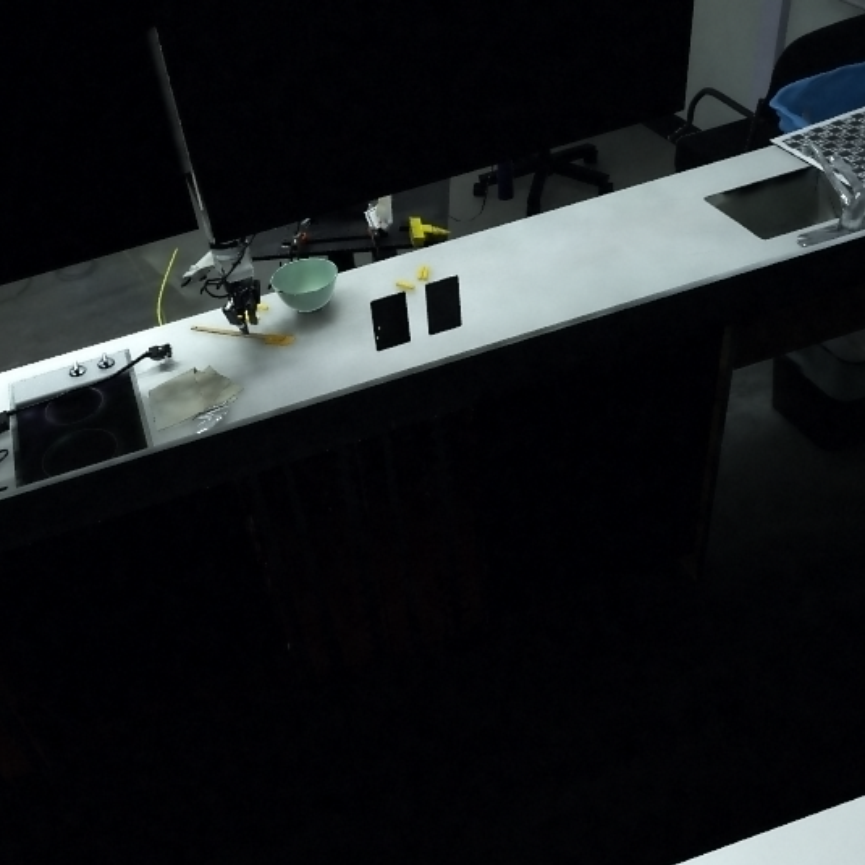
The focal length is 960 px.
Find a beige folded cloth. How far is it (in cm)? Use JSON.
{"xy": [180, 392], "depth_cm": 220.1}
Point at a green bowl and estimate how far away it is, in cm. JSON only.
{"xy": [301, 277], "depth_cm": 243.2}
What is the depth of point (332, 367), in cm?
219.6
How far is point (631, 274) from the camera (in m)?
2.273
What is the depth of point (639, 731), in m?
2.356
